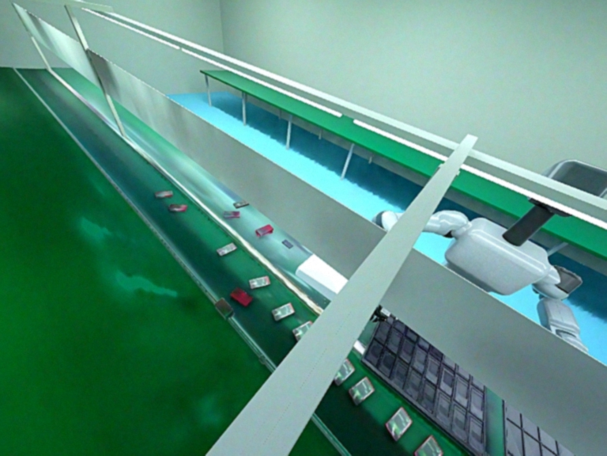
**If you measured from the camera, would the black tray at x=427, y=413 or pixel x=176, y=214 be closer? Return JSON.**
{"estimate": "black tray at x=427, y=413"}

**If you measured from the camera, would the green conveyor belt at x=202, y=233 or pixel x=444, y=275 be closer? Return JSON.**
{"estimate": "pixel x=444, y=275"}

**If you measured from the camera, would pixel x=187, y=145 or pixel x=352, y=313 be closer? Return JSON.**
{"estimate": "pixel x=352, y=313"}

**Estimate depth: pixel x=424, y=391. Give it in inches. Return JSON.**
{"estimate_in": 38.3}

